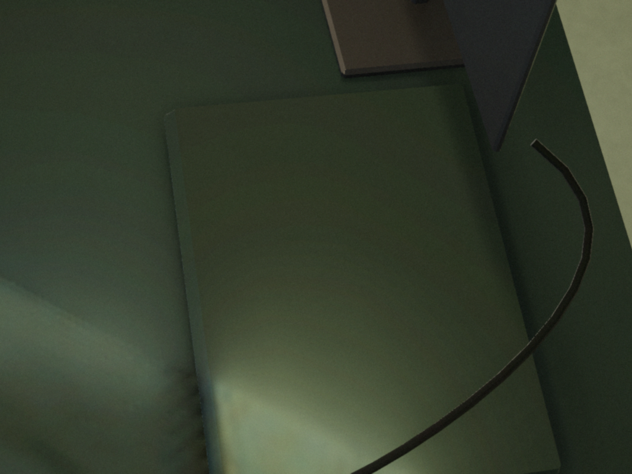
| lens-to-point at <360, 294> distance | 115.6 cm. |
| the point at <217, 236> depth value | 117.0 cm. |
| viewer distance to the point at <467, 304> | 116.2 cm. |
